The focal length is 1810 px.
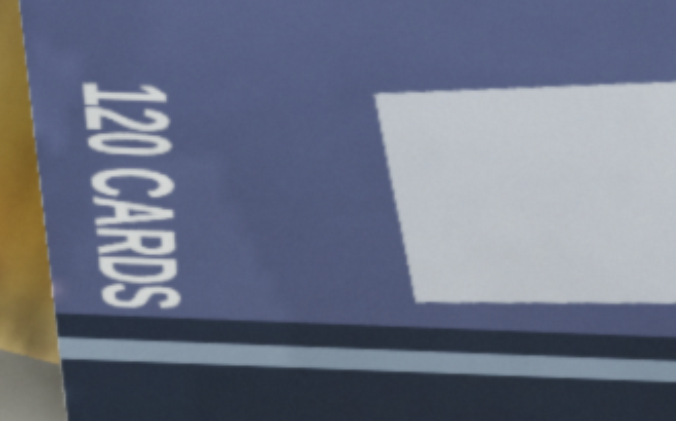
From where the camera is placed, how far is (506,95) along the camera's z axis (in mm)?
194

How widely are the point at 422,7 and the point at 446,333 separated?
47 mm

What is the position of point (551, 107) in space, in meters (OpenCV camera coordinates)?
(0.023, -0.011, 0.194)

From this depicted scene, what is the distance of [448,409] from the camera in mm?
225

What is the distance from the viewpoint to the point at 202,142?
0.200 meters

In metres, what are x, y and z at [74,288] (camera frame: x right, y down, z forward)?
(-0.031, 0.009, 0.216)

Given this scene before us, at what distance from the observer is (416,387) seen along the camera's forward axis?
223 millimetres

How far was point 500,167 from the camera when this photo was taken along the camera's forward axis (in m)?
0.200

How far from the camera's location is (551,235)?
0.206m

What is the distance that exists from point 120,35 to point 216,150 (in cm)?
1.8

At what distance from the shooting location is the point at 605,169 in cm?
19.9

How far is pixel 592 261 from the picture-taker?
20.8cm

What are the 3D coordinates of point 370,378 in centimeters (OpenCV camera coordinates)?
(0.4, 2.0, 22.3)

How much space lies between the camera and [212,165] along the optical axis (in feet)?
0.664

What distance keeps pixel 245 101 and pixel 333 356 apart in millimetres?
39
